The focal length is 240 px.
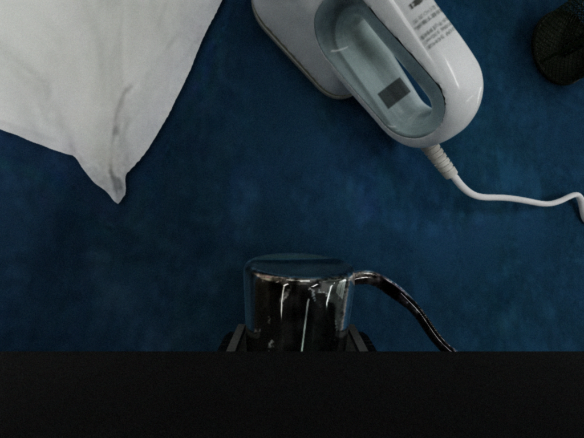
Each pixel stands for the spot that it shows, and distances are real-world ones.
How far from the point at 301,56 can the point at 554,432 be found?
0.240 meters

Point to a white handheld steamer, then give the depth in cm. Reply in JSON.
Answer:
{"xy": [353, 35], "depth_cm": 18.4}

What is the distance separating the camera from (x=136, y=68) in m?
0.191

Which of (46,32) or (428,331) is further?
(46,32)

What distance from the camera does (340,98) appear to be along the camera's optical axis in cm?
22.1

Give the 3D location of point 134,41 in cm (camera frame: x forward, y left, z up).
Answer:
(19.0, 12.2, 13.8)

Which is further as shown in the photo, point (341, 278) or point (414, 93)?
point (414, 93)

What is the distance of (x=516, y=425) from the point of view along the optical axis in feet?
0.048

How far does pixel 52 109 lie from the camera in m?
0.180

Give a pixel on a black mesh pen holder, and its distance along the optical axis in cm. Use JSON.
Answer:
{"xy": [550, 55], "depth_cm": 24.6}

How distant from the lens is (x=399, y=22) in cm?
13.8

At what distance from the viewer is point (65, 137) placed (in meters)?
0.182

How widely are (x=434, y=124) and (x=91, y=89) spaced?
24.9 centimetres

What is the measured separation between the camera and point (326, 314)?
125 mm

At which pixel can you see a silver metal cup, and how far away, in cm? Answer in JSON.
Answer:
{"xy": [280, 312], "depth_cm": 12.3}

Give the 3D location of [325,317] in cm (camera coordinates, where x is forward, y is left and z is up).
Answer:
(12.5, -1.7, -5.1)

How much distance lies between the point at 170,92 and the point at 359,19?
0.504ft

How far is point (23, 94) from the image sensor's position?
177 millimetres

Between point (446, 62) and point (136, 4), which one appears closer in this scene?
point (446, 62)

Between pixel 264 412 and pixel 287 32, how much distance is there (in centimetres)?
24.0
